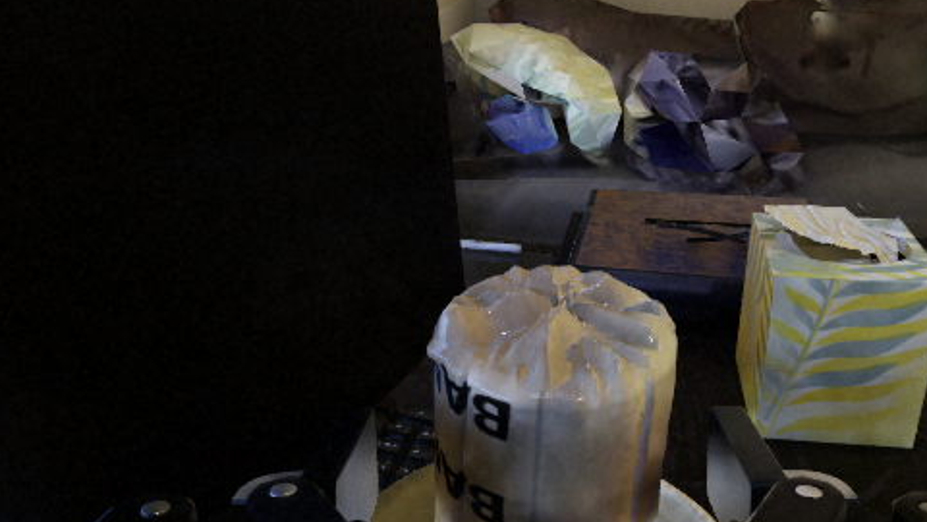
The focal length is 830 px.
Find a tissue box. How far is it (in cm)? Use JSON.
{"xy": [842, 354], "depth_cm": 55.7}
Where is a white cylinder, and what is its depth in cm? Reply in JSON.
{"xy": [506, 414], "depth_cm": 14.8}
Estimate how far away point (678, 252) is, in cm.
78.1
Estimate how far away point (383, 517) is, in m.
0.219
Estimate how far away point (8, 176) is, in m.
0.256
